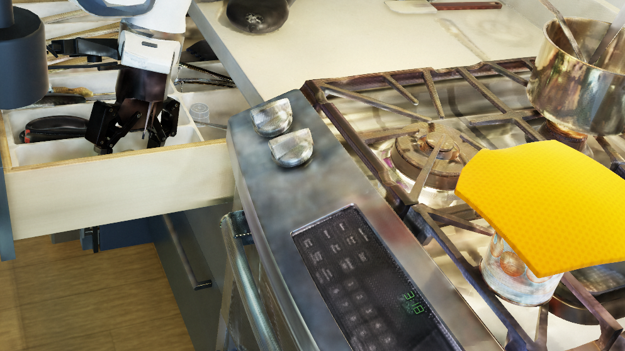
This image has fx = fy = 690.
Q: Tell me how far into the scene the mat at (554, 207) sits, measured from the camera. Measure in cm. Tell me briefly.
A: About 60.7 cm from the camera.
Q: How far does the spot at (78, 124) lie from the point of view of this shot, in cm? Answer in a sentence.
A: Its depth is about 108.9 cm.
Q: Now determine: the spatula at (440, 6) or the range knob at (278, 120), which is farther from the camera? Answer in a sentence.
A: It's the spatula.
Q: What's the straight distance from the mat at (554, 207) over to the spatula at (440, 6), in cm? Tell me briefly.
A: About 80.4 cm, straight-line.
Q: Please compute the straight-line distance between the range knob at (278, 120) and the spot at (236, 204). Measure in cm. Answer in a sentence.
A: It comes to 18.8 cm.
Q: What's the distance between the spot at (371, 187) and the spot at (456, 323), in cm? Tell me briefly.
A: Best guess: 19.9 cm.
Q: From the camera, how far is the spot at (456, 323), in cm? Tell me briefly.
A: 66.3 cm from the camera.
